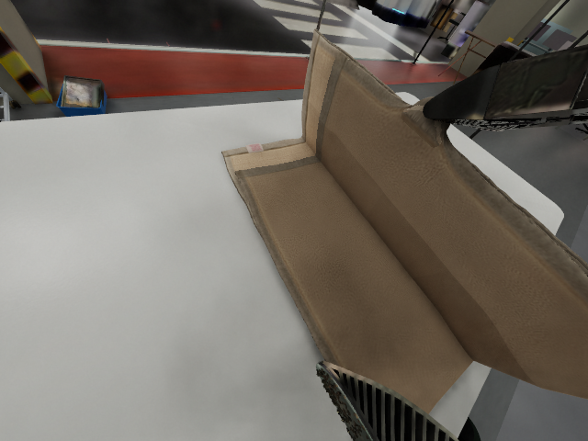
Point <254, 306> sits 222mm from the camera.
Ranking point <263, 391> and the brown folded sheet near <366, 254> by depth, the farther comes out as the brown folded sheet near <366, 254>.
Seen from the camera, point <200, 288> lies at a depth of 218mm.
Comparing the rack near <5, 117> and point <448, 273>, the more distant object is the rack near <5, 117>.
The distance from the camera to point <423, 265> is 237mm.
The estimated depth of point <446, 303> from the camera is 234mm.
